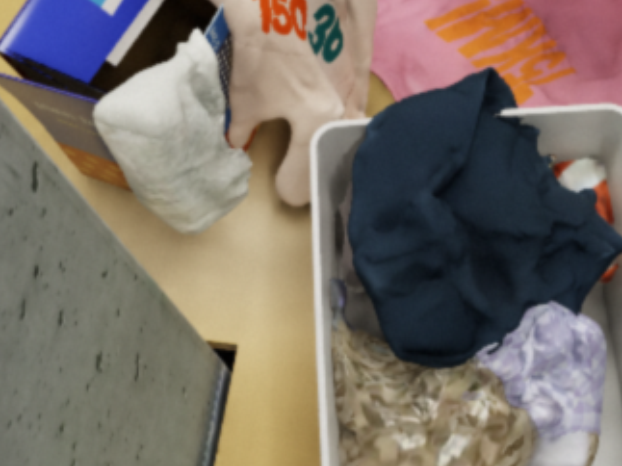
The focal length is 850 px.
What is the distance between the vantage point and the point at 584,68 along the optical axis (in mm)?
940

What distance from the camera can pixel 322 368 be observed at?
682 mm

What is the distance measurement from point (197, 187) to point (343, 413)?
236mm

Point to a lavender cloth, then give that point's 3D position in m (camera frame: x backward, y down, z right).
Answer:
(569,353), at (-0.713, 0.102, 0.219)

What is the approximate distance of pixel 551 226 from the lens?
0.708m

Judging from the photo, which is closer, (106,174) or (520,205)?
(520,205)

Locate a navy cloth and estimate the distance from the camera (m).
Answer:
[436,158], 0.725 m

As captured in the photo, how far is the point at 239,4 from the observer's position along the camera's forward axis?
0.734 meters

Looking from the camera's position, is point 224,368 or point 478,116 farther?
point 224,368

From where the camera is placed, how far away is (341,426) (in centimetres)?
74.1

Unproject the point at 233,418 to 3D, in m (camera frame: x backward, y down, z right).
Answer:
(-0.841, 0.181, -0.074)

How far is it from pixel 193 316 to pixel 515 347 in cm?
33.8

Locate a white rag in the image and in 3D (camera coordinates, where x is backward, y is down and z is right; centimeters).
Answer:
[137, 128], at (-70.1, -8.5, -13.9)

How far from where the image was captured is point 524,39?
960mm

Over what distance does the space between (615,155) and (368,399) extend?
0.325 meters

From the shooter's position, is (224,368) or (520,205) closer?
(520,205)

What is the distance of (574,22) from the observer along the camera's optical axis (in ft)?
3.147

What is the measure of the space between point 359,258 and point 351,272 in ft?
0.332

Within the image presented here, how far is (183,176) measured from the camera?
0.744m

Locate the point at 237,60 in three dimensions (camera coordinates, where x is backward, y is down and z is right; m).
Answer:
(-0.774, -0.155, -0.065)
